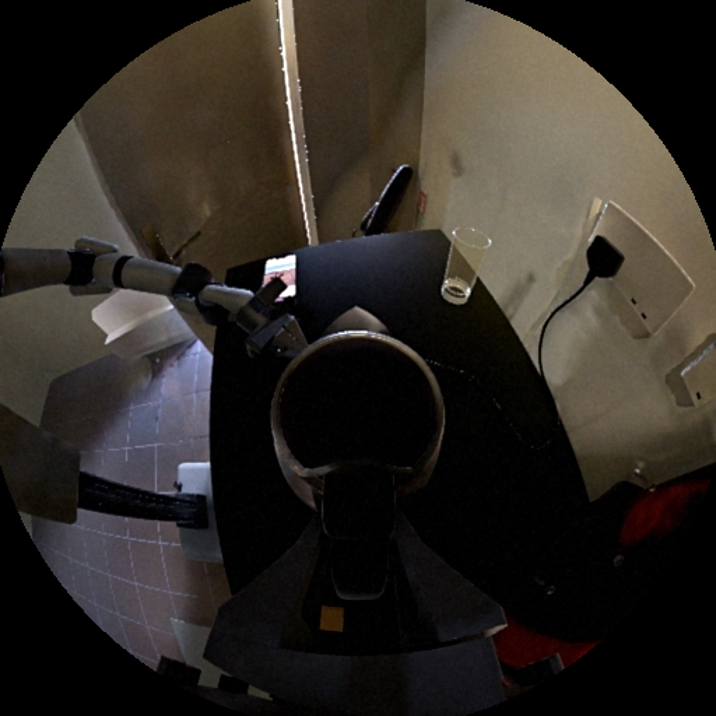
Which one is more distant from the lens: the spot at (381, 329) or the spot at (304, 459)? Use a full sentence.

Comparing how far the spot at (381, 329) and the spot at (304, 459) are from the camera, the farther is the spot at (381, 329).

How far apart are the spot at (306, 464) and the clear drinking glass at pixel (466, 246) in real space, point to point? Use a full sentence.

From the spot at (306, 464) to the clear drinking glass at pixel (466, 246) it is 39.6 centimetres.

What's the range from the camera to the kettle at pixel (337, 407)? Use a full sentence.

From the lens, the kettle at pixel (337, 407) is about 11.3 centimetres away.

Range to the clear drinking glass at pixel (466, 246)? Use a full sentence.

In this image, the depth of the clear drinking glass at pixel (466, 246) is roughly 36.3 centimetres.

